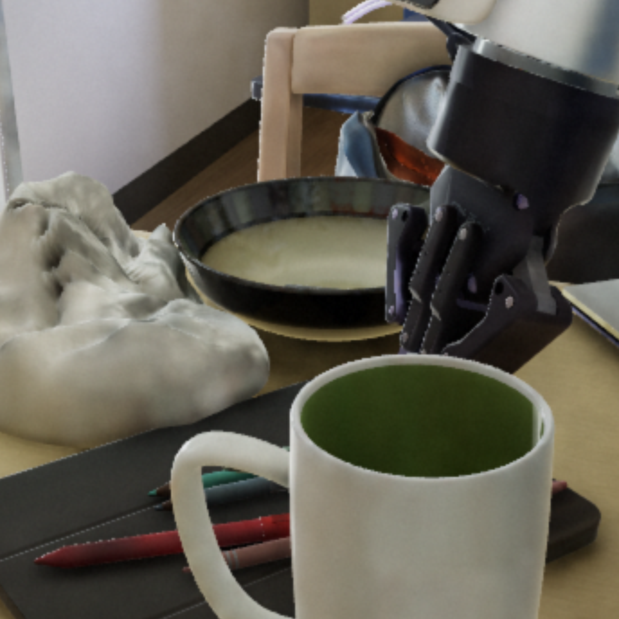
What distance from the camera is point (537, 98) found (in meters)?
0.520

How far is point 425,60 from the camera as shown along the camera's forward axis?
3.702ft

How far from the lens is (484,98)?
20.84 inches

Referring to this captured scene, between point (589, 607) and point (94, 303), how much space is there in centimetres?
30.8

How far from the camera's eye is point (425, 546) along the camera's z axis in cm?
38.9

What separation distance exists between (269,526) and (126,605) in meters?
0.074

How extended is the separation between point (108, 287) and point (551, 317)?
0.295m

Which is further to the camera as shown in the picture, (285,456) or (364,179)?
(364,179)

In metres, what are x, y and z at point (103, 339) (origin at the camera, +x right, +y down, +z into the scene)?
(-0.109, 0.016, 0.690)

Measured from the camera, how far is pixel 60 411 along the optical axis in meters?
0.680

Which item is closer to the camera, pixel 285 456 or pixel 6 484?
pixel 285 456

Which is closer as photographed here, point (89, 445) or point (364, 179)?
point (89, 445)

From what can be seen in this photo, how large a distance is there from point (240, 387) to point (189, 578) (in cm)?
15.7

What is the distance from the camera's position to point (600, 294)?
0.818 m

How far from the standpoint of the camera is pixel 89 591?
55.4 cm

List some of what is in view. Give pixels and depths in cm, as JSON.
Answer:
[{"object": "metal paper towel holder", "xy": [11, 135], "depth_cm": 78.7}, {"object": "white mug", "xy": [394, 459], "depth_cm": 47.1}, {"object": "red pen", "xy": [148, 544], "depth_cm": 57.1}]

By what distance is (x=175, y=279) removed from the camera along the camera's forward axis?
77.7 centimetres

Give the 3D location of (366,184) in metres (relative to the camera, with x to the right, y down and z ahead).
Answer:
(0.039, -0.086, 0.898)
